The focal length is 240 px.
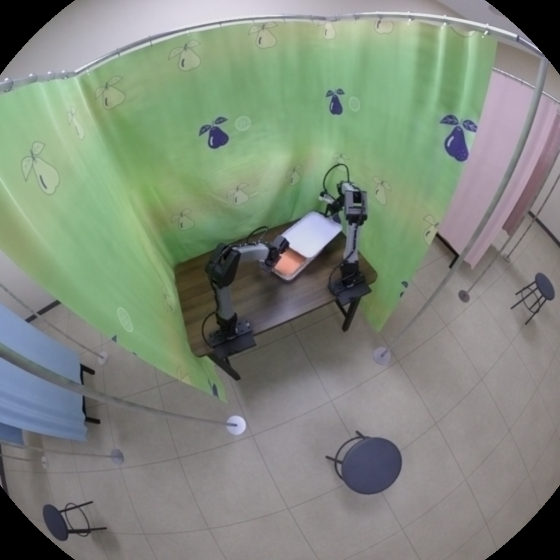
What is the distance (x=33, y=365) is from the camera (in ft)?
0.749

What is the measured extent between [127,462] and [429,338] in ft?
8.736

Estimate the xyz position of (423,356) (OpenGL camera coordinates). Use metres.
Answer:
(1.139, -0.609, -1.596)

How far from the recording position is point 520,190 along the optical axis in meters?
0.986

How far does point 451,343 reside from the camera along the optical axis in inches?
63.55

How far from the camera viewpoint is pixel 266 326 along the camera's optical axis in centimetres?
108.2

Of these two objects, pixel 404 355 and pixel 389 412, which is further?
pixel 404 355

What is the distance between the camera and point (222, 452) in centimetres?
132.6

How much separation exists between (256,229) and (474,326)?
2110 mm

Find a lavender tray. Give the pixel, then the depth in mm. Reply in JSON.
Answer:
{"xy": [310, 227], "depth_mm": 1278}

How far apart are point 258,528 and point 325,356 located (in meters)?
1.389

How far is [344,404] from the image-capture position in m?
1.476

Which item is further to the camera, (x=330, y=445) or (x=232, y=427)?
(x=232, y=427)

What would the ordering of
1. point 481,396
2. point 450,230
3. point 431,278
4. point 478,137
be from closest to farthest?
point 478,137, point 481,396, point 450,230, point 431,278

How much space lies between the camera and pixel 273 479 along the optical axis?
1.201 meters

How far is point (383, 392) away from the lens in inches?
58.53

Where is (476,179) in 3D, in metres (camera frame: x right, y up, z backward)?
(1.565, 0.806, -1.337)

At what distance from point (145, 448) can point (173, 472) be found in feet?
0.983
